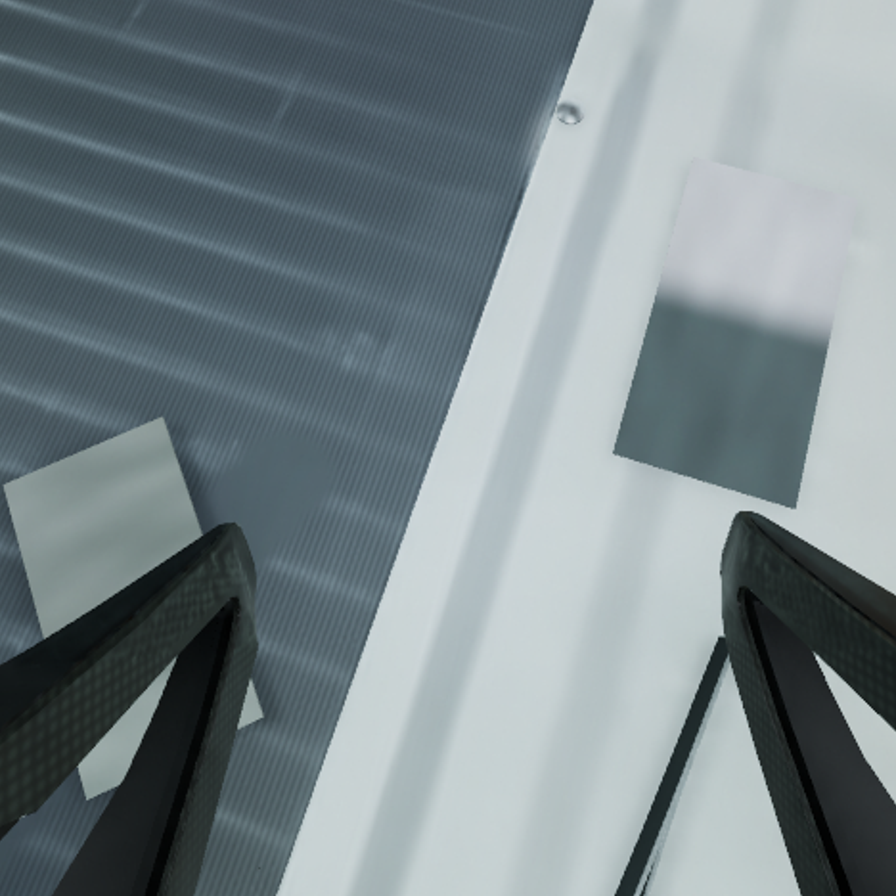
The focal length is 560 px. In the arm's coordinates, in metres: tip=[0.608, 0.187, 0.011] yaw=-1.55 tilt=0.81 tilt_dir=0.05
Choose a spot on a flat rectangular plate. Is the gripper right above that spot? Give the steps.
Flat rectangular plate: at (728, 368)
Where the gripper would land: (488, 547)
Error right in the image ~ 0.074 m
Error up in the image ~ 0.051 m
Image right, in the arm's axes = (cos(yaw), sin(yaw)) = (cos(-1.55), sin(-1.55)) = (0.021, -1.000)
Image up, in the arm's axes = (-sin(yaw), cos(yaw)) = (1.000, 0.021)
Move = error right * image right + error up * image up = 0.074 * (0.021, -1.000) + 0.051 * (1.000, 0.021) = (0.053, -0.073) m
New position = tip + move = (0.608, 0.187) + (0.053, -0.073) = (0.661, 0.114) m
Length of the move = sqrt(0.053**2 + (-0.073)**2) = 0.090 m
Lined up (within 0.02 m)? 0.090 >= 0.02, so no
